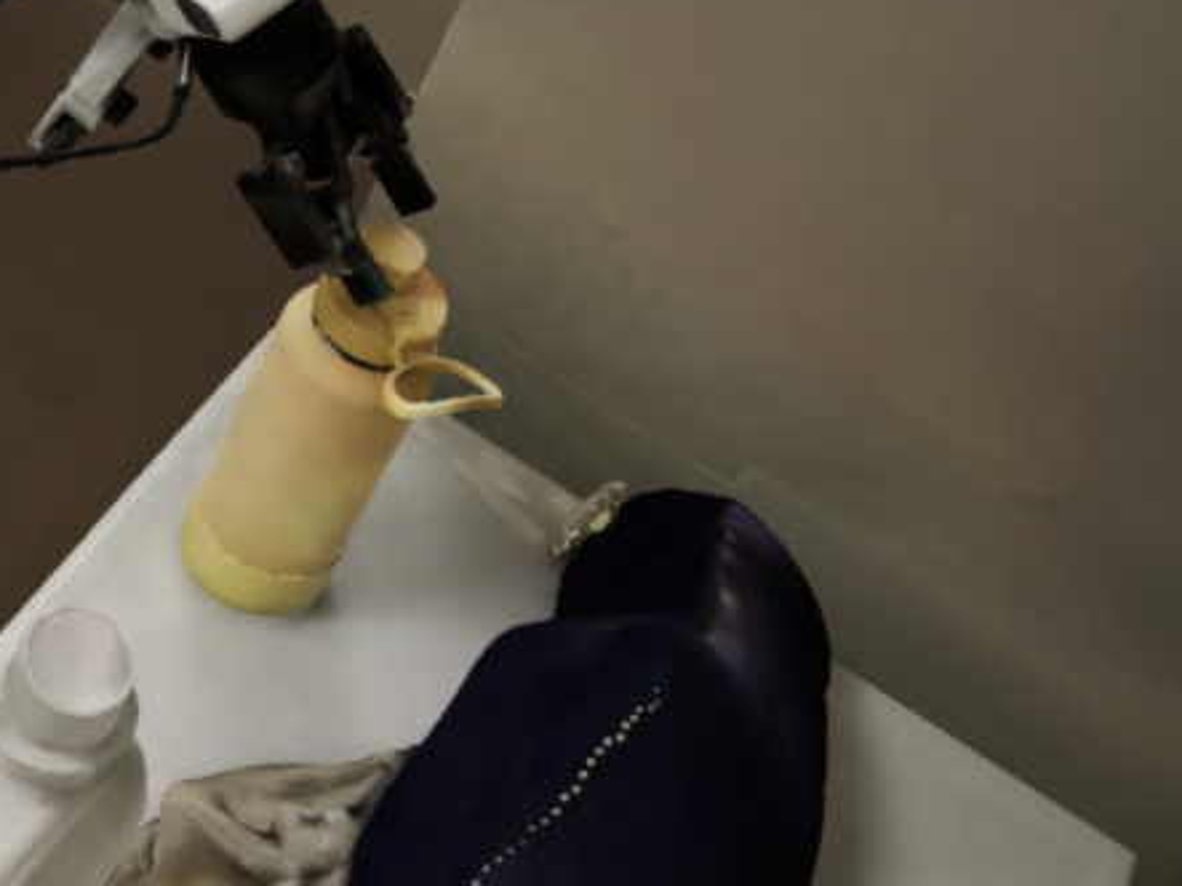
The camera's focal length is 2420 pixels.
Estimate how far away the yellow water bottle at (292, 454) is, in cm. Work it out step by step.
True span ≈ 9.0 cm
Edge pixels: (229, 423), (373, 495)
Span in pixels = √((373 - 229)² + (495 - 423)²) = 161 px
Distance = focal length · true span / span in pixels = 2420 · 9.0 / 161 = 135.3 cm
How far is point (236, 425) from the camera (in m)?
1.357
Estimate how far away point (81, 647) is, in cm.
98.6
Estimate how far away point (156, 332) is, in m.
3.148
